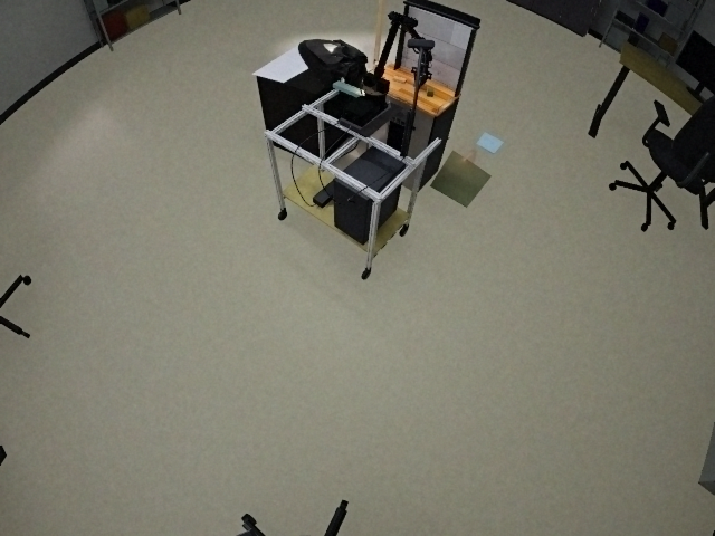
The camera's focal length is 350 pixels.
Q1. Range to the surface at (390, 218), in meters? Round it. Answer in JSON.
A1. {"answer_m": 1.5}

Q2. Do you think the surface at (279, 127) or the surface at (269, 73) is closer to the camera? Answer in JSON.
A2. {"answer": "surface at (279, 127)"}

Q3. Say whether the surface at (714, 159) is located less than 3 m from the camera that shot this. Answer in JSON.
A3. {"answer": true}

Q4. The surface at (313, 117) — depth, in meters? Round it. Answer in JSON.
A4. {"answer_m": 1.6}

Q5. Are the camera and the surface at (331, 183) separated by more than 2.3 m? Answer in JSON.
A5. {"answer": false}

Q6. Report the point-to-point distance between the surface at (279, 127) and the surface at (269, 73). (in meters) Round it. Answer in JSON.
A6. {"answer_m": 0.5}

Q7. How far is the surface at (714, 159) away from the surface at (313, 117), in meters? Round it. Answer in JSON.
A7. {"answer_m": 2.3}

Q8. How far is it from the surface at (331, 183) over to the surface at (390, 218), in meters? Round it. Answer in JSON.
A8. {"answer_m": 0.3}

